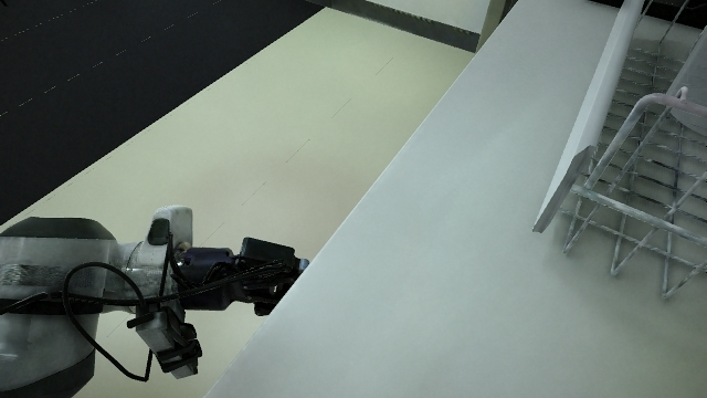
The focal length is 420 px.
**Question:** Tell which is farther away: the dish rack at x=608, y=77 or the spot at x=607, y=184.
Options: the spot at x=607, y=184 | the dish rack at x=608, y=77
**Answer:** the spot at x=607, y=184

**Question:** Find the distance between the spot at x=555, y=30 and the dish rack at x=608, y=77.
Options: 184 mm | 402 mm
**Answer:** 402 mm

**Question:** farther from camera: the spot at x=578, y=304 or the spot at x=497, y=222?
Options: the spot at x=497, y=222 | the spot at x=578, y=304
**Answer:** the spot at x=497, y=222

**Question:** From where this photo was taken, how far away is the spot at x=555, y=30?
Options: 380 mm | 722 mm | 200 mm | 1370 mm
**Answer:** 722 mm

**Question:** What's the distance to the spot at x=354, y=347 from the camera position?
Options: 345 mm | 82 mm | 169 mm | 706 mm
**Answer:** 345 mm

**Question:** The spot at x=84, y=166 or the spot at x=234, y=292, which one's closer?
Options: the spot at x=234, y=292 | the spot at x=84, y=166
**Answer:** the spot at x=234, y=292

